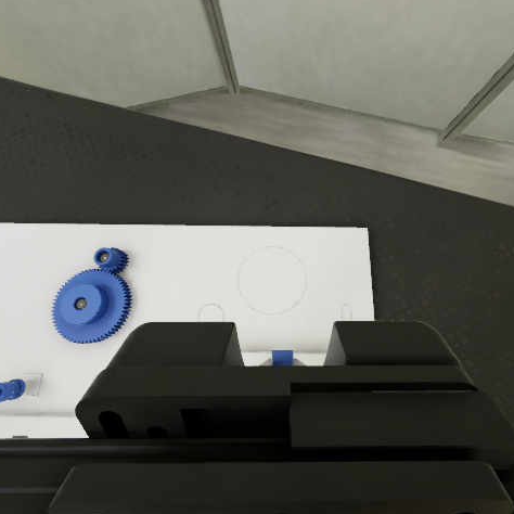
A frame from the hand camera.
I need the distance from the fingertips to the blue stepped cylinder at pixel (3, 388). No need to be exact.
About 21 centimeters.
